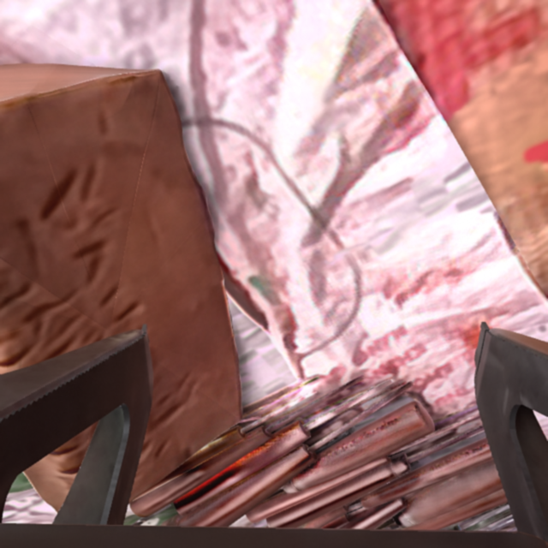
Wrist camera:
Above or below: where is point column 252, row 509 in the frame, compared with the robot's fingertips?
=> Below
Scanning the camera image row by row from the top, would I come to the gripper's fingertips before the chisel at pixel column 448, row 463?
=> Yes
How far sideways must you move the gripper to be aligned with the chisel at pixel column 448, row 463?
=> Right by 10.5 cm
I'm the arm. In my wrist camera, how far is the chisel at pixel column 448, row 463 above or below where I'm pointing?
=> Down by 19.2 cm
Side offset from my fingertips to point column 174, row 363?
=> Left by 5.7 cm
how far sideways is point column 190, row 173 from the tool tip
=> Left by 4.3 cm
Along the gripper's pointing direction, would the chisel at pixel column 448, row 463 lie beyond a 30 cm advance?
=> No
